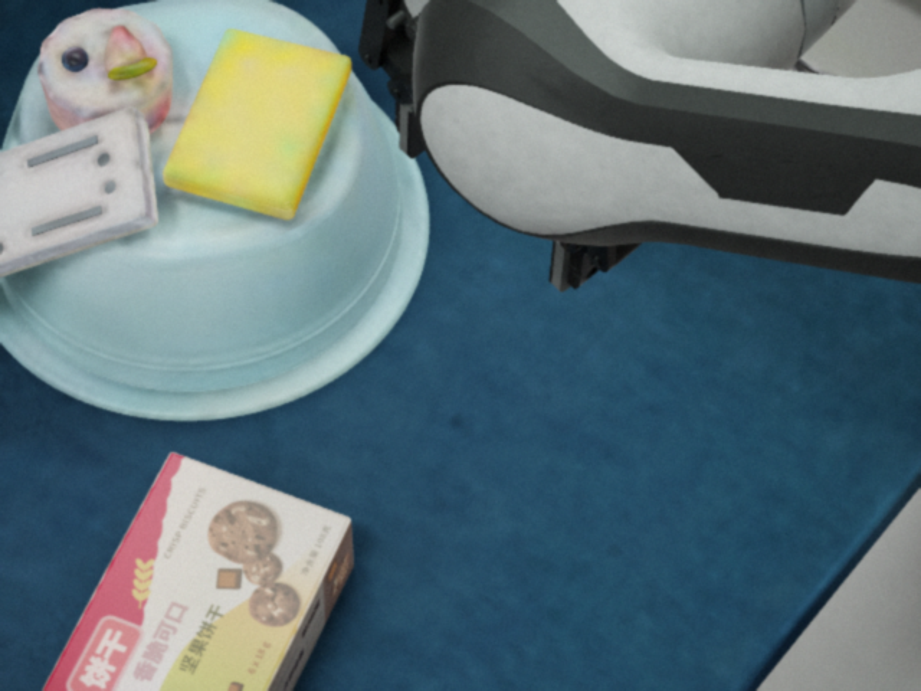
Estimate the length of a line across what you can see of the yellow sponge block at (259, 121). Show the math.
True size ≈ 7.2 cm
Endpoints: (196, 96), (322, 146)
Size in pixels = √((322 − 196)² + (146 − 96)²) = 136 px
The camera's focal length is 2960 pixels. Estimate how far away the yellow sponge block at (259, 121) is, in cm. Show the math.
Depth = focal length × true size ÷ size in pixels = 2960 × 7.2 ÷ 136 = 156.7 cm
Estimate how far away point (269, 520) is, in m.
1.474
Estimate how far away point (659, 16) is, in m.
0.949
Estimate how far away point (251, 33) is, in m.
1.566
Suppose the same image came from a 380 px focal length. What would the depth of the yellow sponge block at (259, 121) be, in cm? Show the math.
Depth = focal length × true size ÷ size in pixels = 380 × 7.2 ÷ 136 = 20.1 cm
